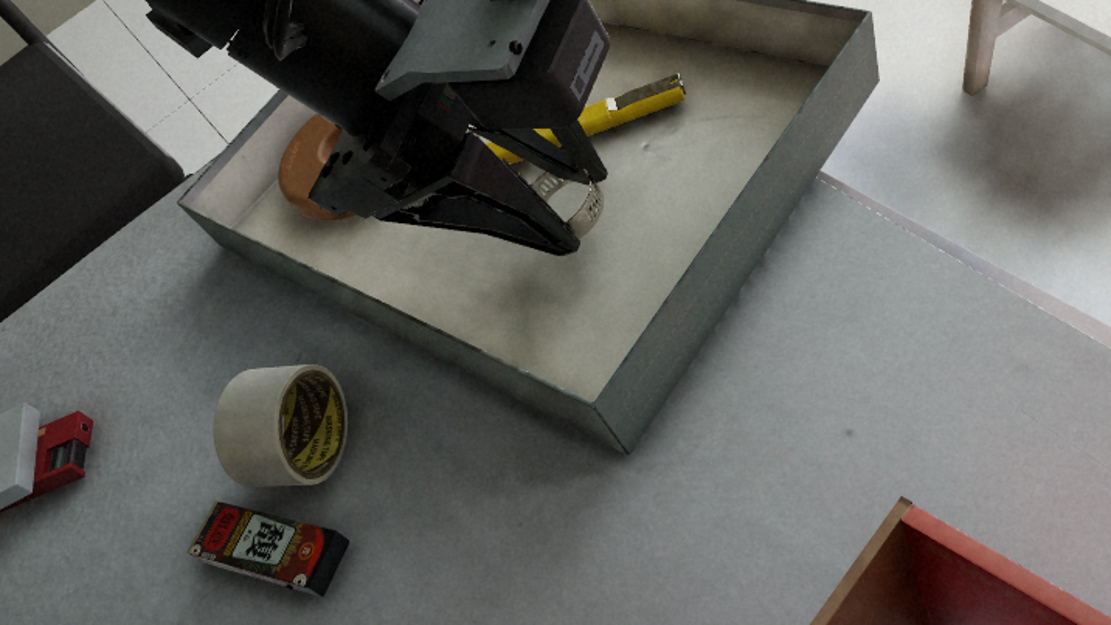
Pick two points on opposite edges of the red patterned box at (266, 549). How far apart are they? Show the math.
Real span: about 2.5 cm
Opposite edges: (259, 578), (276, 516)
Apparent span = sqrt((276 - 259)^2 + (578 - 516)^2) = 64 px
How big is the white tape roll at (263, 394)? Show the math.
Real span: about 5.7 cm
Opposite edges: (212, 428), (347, 423)
Apparent span = sqrt((347 - 212)^2 + (428 - 423)^2) = 135 px
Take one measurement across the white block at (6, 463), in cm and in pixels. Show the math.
Real span: about 5.1 cm
Opposite edges: (0, 508), (15, 408)
Apparent span = sqrt((15 - 0)^2 + (508 - 408)^2) = 101 px
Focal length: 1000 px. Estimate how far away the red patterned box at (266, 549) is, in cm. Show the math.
Distance = focal length * real span / apparent span = 1000 * 2.5 / 64 = 39.1 cm
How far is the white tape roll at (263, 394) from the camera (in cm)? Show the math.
Distance = focal length * real span / apparent span = 1000 * 5.7 / 135 = 42.2 cm
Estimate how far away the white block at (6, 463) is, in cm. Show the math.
Distance = focal length * real span / apparent span = 1000 * 5.1 / 101 = 50.5 cm
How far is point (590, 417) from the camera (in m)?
0.368
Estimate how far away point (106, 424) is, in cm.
49.6
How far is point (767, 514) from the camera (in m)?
0.350
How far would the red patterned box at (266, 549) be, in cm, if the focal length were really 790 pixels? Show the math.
Distance = focal length * real span / apparent span = 790 * 2.5 / 64 = 30.9 cm
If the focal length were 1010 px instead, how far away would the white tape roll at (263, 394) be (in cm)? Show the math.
Distance = focal length * real span / apparent span = 1010 * 5.7 / 135 = 42.6 cm
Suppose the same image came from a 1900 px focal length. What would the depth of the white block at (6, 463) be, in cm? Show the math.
Distance = focal length * real span / apparent span = 1900 * 5.1 / 101 = 95.9 cm
